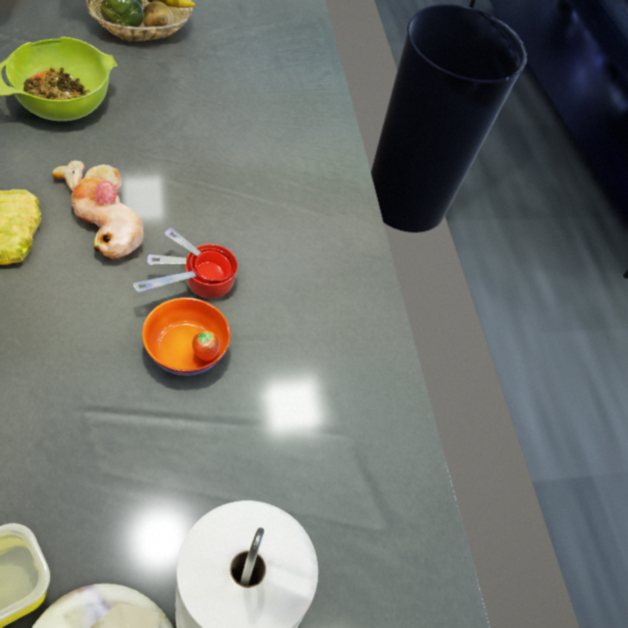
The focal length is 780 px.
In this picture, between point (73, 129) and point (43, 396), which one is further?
point (73, 129)

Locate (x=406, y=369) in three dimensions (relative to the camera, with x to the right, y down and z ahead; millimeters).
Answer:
(159, 95, 1344)

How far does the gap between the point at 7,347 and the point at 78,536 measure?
336 mm

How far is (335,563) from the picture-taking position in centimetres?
113.5

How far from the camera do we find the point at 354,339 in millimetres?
1362

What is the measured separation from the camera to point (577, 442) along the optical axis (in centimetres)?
239.1

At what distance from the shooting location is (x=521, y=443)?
235.7 cm

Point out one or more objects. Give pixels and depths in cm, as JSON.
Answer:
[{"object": "red measuring cup", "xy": [202, 287], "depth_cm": 132.6}, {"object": "small red fruit", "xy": [205, 350], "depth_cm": 124.0}, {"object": "lime green bowl", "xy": [79, 59], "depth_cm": 157.1}, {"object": "pink plush animal", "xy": [89, 201], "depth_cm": 137.3}]

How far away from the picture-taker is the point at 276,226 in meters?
1.477

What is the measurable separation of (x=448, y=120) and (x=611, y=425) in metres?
1.073

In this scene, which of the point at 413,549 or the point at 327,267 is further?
the point at 327,267

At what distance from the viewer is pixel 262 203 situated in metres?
1.504

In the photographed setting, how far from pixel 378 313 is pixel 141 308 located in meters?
0.414

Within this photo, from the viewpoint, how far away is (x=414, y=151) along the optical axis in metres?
2.457

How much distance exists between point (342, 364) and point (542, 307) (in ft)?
5.023

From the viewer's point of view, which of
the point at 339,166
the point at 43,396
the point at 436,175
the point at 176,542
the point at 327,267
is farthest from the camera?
the point at 436,175

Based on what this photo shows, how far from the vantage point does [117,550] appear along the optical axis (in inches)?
43.09

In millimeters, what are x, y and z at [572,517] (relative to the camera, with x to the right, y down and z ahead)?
(743, 585, 2246)
